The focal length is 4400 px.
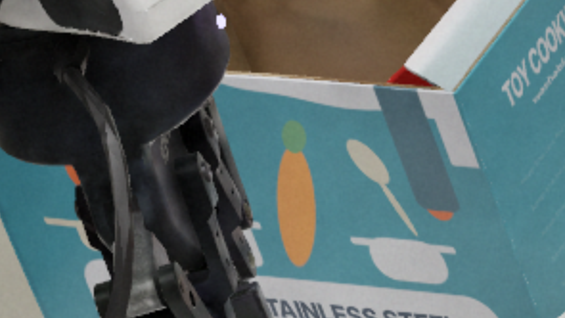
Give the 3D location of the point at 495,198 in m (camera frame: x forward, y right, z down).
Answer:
(1.442, 0.070, 0.013)

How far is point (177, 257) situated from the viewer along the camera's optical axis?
1276 millimetres

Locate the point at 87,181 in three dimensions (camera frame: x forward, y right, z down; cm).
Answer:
(125.3, -5.6, 0.6)

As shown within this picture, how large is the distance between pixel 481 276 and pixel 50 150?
0.849ft

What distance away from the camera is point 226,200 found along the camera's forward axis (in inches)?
51.74

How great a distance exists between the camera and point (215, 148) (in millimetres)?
1303

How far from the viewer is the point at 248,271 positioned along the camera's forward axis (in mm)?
1336

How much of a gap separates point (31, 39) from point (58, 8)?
0.105ft

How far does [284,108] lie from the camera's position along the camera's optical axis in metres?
1.468

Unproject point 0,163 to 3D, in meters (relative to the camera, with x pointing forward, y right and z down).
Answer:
(1.573, -0.101, 0.002)

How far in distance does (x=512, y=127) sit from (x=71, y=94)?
0.249m

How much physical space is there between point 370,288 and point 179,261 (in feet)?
0.763

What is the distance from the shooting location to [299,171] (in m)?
1.484

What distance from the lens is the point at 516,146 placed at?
1450mm

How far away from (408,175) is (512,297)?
0.180 feet

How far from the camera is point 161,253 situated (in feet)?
4.115

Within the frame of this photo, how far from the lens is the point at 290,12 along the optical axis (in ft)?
5.472
